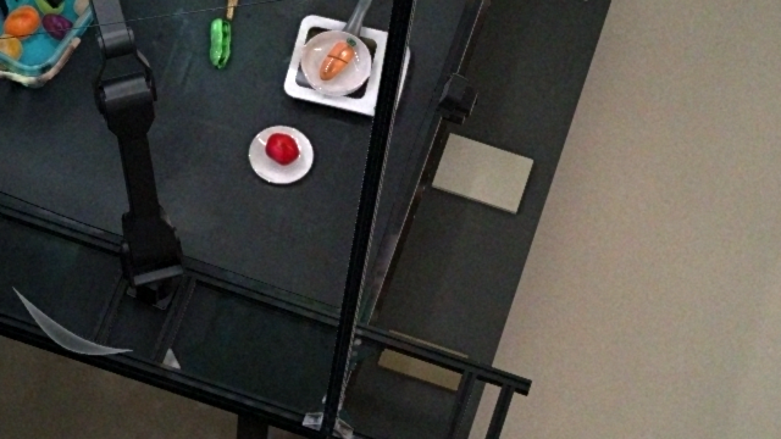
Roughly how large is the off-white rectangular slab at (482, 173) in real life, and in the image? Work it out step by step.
Real span ≈ 14.3 cm
Edges: (440, 159), (524, 187)
Apparent span = √((524 − 440)² + (187 − 159)²) = 89 px
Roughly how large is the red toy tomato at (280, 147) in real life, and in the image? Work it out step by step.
Real span ≈ 5.3 cm
Edges: (269, 136), (294, 160)
Apparent span = √((294 − 269)² + (160 − 136)²) = 35 px
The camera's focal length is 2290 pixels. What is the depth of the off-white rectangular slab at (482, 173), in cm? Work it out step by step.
Distance = focal length × real span / apparent span = 2290 × 14.3 / 89 = 367.9 cm
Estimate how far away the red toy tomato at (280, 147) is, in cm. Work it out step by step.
Distance = focal length × real span / apparent span = 2290 × 5.3 / 35 = 346.8 cm
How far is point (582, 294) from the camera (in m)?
4.35
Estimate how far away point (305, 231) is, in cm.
351.8
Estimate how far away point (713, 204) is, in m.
4.46
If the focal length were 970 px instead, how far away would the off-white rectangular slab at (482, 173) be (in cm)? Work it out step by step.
Distance = focal length × real span / apparent span = 970 × 14.3 / 89 = 155.9 cm
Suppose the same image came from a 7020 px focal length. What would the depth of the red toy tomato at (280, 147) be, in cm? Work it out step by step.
Distance = focal length × real span / apparent span = 7020 × 5.3 / 35 = 1063.0 cm
